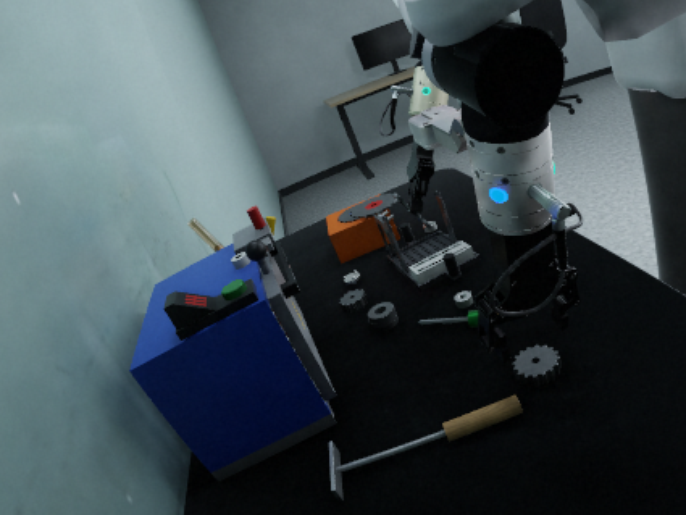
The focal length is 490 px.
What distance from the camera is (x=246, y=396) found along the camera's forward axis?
1.525 feet

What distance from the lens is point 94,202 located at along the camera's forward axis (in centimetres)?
62.5

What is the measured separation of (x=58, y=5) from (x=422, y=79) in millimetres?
646

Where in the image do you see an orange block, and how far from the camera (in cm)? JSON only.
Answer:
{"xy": [351, 247], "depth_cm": 86.2}

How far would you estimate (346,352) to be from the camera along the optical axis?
0.618 metres

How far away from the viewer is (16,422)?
1.010 feet

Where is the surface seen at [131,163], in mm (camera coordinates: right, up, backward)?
(-393, 174, -842)

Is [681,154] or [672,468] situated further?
[681,154]

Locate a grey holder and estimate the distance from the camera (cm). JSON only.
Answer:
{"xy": [423, 262], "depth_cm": 70.0}

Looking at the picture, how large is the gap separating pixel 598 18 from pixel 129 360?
1.868 ft

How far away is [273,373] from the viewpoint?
0.465 meters

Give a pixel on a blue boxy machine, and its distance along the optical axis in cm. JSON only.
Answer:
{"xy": [213, 343], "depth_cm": 44.0}

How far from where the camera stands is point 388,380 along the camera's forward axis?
53.5 centimetres

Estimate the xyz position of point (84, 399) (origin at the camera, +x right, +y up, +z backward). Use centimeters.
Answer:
(-25.3, -13.1, -41.6)

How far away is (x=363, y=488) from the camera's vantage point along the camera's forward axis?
0.409m

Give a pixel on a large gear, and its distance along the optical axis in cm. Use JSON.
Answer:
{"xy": [539, 372], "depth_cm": 42.5}

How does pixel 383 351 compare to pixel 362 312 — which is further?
pixel 362 312

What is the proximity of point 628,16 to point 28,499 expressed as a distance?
0.486m

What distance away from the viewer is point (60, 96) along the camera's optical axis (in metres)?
0.615

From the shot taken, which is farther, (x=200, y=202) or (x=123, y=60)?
(x=200, y=202)

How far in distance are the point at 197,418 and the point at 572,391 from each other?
36.4 centimetres
